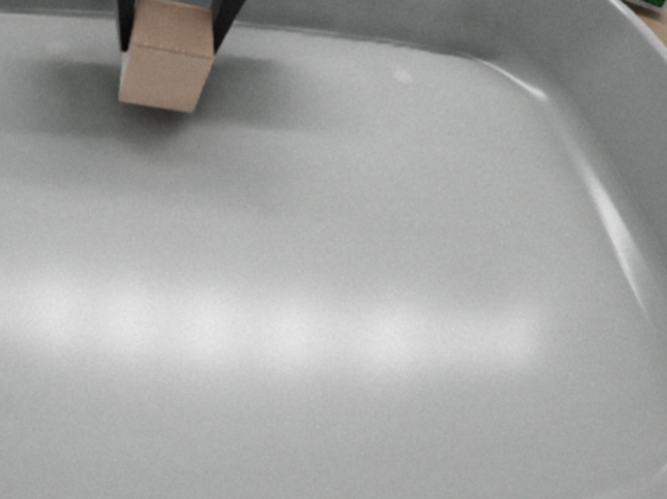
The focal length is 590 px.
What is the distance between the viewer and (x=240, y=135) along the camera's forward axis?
34.6cm

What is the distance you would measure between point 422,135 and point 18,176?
25.7cm

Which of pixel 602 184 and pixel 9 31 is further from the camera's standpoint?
pixel 602 184

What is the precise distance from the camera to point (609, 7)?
16.53 inches

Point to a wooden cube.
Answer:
[163, 32]

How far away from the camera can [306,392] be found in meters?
0.261

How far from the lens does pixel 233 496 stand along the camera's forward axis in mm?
224

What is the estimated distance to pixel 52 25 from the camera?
14.22 inches

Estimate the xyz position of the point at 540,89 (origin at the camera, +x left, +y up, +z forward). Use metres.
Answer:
(-0.178, 0.132, 0.471)

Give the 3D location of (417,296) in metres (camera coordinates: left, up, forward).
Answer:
(-0.045, -0.025, 0.312)

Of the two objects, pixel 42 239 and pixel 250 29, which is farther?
pixel 250 29

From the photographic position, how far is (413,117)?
0.405m

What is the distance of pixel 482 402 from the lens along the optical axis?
0.283m

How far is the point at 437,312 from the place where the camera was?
0.309 metres

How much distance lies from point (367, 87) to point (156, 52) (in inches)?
6.74

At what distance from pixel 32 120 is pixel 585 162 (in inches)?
15.24

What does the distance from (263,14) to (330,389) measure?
0.966 ft

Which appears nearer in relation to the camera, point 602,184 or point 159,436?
point 159,436
